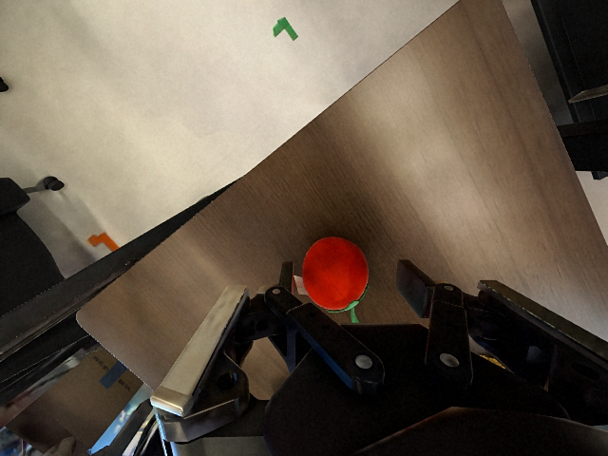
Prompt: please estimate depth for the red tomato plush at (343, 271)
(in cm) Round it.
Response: 15

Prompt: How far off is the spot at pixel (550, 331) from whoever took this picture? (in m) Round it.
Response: 0.08

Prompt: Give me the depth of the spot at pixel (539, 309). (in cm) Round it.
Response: 9

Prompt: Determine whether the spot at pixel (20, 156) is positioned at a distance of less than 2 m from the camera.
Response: yes

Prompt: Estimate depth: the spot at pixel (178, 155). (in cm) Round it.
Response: 89

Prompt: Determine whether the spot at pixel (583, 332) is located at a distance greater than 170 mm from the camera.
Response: no

